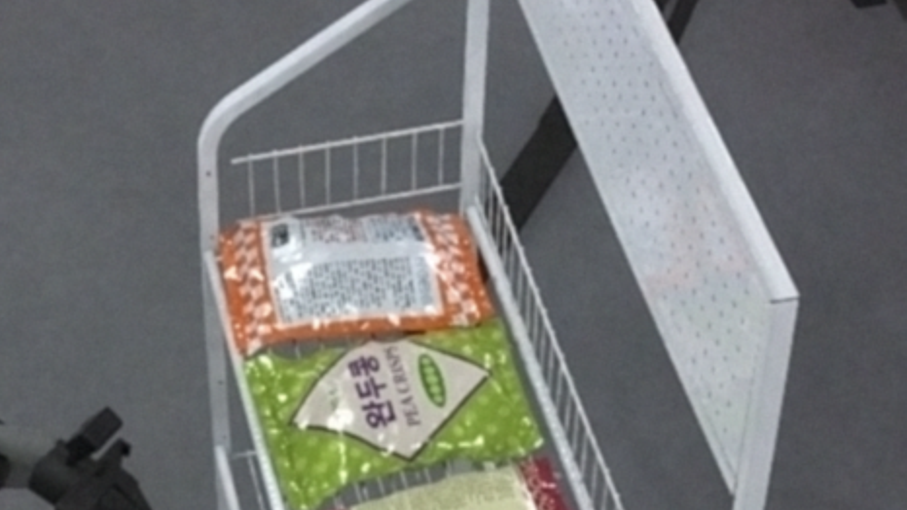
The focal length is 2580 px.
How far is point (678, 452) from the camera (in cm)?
332.1
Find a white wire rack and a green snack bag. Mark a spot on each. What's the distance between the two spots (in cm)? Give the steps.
White wire rack: at (697, 135), depth ~ 165.1 cm
Green snack bag: at (431, 413), depth ~ 215.2 cm
Offset across the image ~ 24.6 cm
Depth offset = 215.2 - 165.1 = 50.1 cm
Total distance = sqrt(offset across the image**2 + depth offset**2) = sqrt(24.6**2 + 50.1**2) = 55.8 cm
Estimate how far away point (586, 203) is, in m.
3.671
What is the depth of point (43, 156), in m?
3.780
